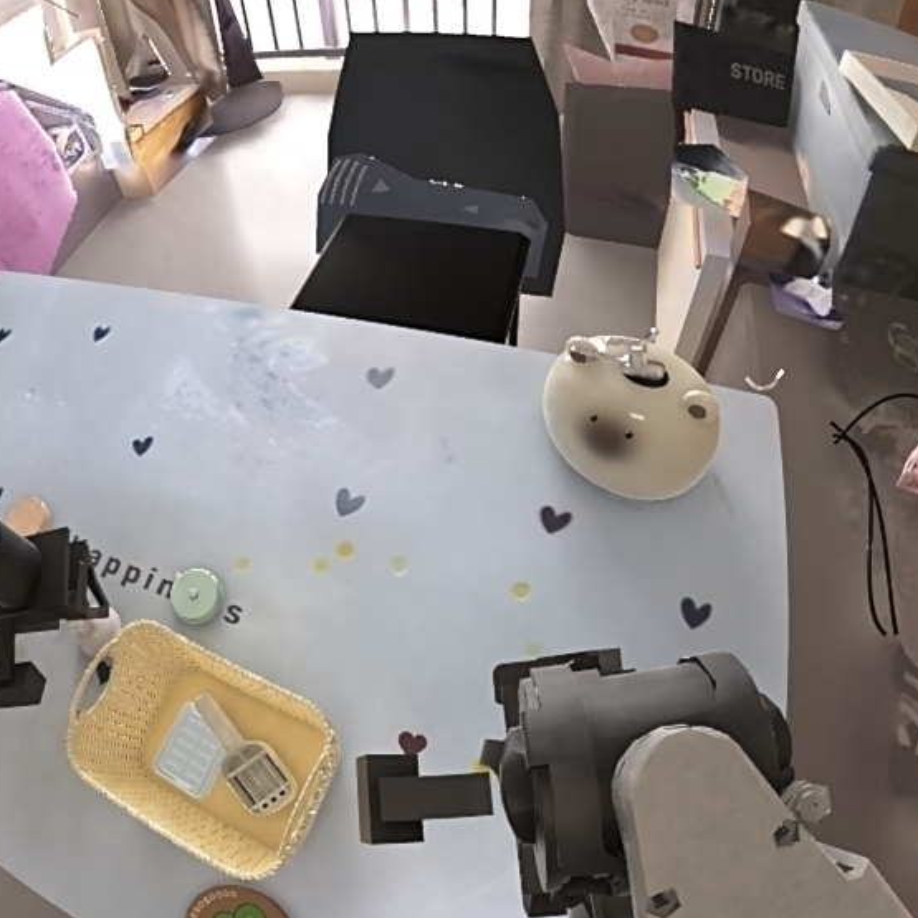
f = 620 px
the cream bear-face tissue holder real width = 169 millimetres
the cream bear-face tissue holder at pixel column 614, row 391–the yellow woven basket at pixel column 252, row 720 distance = 414 millimetres
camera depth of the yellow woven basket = 444 millimetres
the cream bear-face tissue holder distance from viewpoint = 514 millimetres
